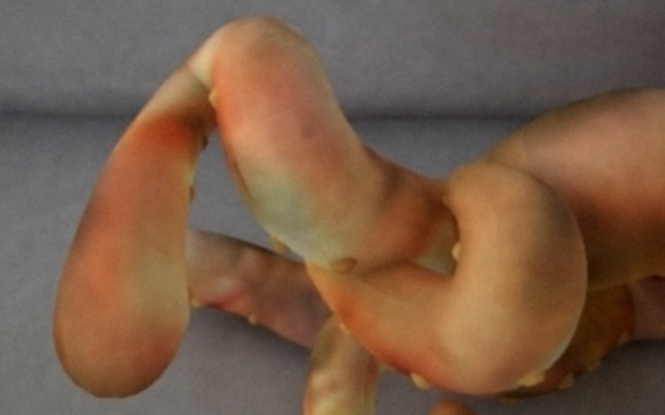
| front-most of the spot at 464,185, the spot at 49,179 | spot at 464,185 |
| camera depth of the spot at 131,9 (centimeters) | 41 |
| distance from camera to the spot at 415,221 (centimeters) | 20 |
